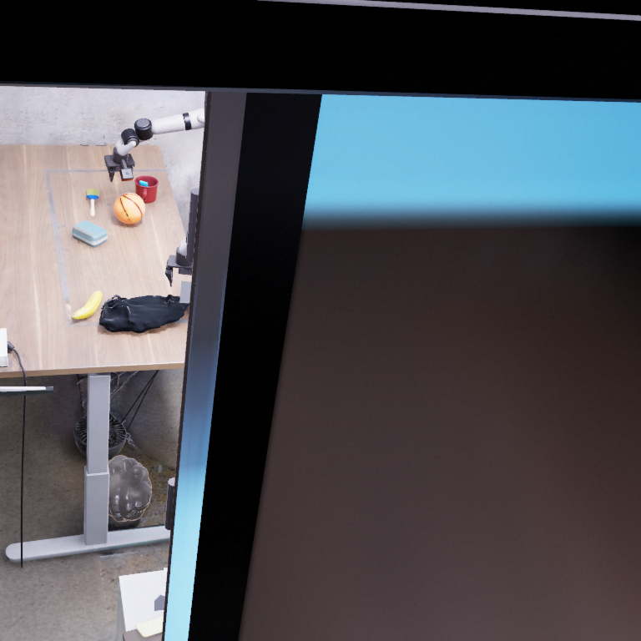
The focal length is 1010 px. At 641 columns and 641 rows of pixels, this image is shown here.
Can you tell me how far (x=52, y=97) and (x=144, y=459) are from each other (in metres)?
1.524

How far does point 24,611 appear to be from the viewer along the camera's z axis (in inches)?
134.82

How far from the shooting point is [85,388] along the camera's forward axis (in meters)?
4.370

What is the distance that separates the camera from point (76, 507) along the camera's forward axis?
382.7cm

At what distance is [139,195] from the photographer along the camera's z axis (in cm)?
396.6

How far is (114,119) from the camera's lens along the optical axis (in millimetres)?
4275

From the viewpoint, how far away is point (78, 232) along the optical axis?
368.3 centimetres

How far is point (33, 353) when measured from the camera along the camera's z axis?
3.162 meters

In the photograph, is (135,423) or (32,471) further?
(135,423)

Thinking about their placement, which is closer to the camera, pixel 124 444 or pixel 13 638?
pixel 13 638

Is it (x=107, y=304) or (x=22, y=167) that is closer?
(x=107, y=304)

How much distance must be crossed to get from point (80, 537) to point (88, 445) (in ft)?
1.607

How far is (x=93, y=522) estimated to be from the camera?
3579mm

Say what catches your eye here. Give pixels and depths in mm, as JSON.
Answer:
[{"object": "teal case", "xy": [85, 236], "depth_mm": 3671}, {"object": "orange ball", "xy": [128, 206], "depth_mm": 3770}]

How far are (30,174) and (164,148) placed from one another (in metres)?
0.625

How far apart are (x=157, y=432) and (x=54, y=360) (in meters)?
1.129

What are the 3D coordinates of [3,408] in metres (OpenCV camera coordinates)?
(-1.311, 0.364, 4.199)

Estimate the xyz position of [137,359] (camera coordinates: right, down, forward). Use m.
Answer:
(-0.580, 0.123, 3.211)
